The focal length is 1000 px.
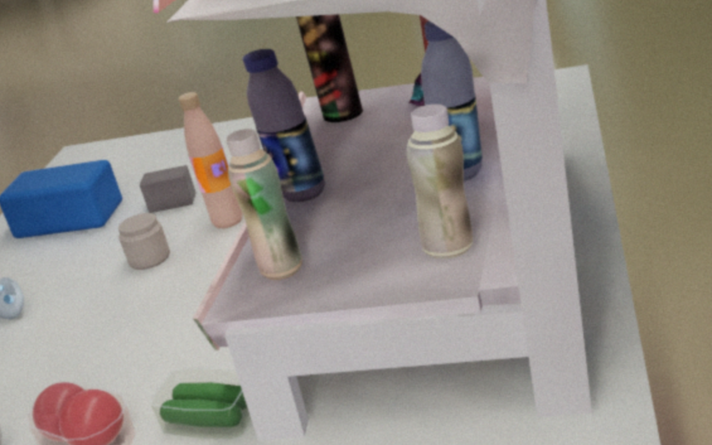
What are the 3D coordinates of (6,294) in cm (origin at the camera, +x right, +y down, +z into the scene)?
(-54.2, 11.2, 154.0)

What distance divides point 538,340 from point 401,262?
0.596ft

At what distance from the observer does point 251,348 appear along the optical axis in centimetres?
109.4

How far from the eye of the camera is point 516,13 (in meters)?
0.88

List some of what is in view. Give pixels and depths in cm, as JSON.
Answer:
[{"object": "blue box", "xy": [81, 204], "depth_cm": 175.7}, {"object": "dark purple-grey bottle", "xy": [299, 165], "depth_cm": 129.3}, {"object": "pink drink bottle", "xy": [219, 201], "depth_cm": 164.7}, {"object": "cream bottle", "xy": [425, 163], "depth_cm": 105.6}]

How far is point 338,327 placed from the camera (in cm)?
106.6

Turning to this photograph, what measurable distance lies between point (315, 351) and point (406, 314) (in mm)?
110

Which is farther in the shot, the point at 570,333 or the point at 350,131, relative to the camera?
the point at 350,131

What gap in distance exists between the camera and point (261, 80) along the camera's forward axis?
4.092ft

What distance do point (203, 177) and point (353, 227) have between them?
1.561ft

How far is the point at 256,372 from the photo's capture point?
43.68 inches

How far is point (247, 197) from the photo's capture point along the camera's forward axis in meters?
1.10

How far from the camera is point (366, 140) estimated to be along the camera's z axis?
57.58 inches

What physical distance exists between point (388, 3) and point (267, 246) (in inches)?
13.83

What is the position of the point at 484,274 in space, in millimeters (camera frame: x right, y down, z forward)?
(138, 55, 1070)

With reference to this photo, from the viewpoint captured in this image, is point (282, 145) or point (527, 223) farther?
point (282, 145)

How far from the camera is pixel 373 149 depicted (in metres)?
1.43

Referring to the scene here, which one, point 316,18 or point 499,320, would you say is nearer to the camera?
point 499,320
